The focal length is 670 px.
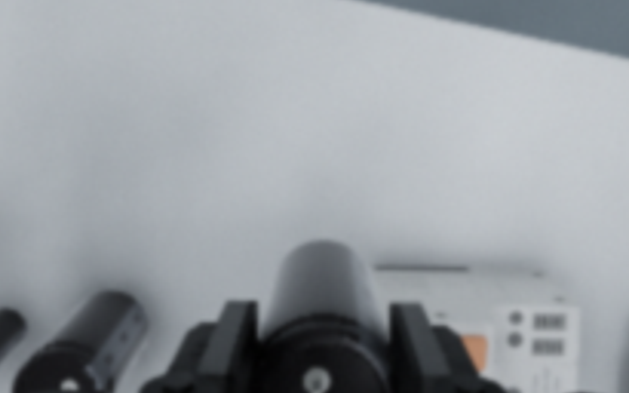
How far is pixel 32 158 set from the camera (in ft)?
0.873

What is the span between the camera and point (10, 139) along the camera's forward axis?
0.868ft

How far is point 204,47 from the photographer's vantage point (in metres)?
0.254

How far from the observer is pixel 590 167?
262 millimetres

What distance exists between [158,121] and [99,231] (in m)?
0.050

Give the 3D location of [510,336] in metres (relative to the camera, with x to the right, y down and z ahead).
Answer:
(0.067, 0.046, 0.237)

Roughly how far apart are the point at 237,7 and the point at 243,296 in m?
0.114

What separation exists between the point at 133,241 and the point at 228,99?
68mm

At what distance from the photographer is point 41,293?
27.9 cm

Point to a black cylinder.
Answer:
[317, 302]

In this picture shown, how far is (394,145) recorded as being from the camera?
10.31 inches

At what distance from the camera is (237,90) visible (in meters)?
0.258

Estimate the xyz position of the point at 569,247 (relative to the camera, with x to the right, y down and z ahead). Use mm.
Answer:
(102, 18, 270)

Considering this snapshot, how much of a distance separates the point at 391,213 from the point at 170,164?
89 mm

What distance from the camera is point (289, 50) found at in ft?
0.833
